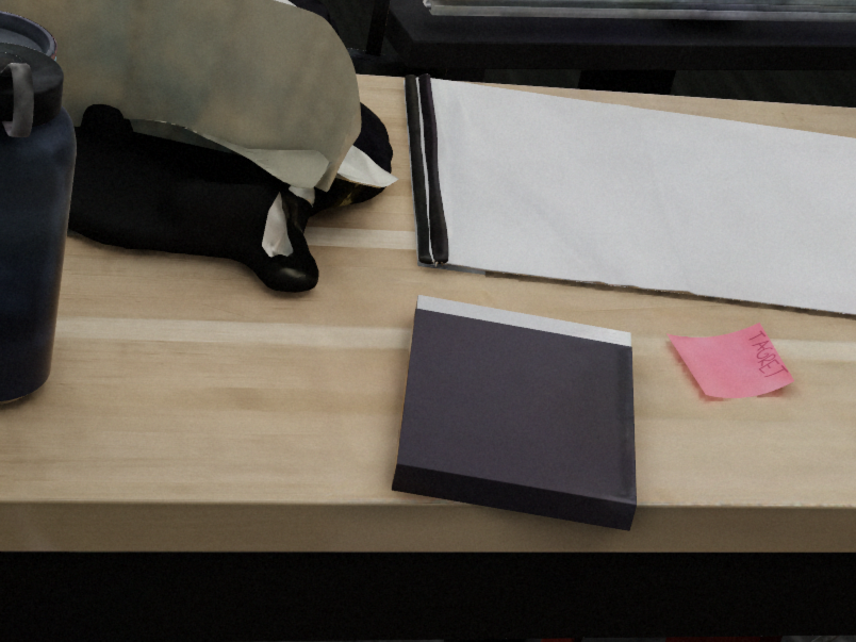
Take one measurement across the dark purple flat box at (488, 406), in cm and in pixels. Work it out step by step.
Actual span ≈ 15.0 cm
Opposite edges: (403, 392), (634, 431)
Apparent span = √((634 - 403)² + (431 - 392)²) = 234 px
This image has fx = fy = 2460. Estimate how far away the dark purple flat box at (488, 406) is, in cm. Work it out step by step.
Distance from the camera = focal length × actual span / apparent span = 2460 × 15.0 / 234 = 157.7 cm
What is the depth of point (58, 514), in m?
1.429
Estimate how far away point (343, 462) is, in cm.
151.6
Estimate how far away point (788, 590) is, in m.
1.621
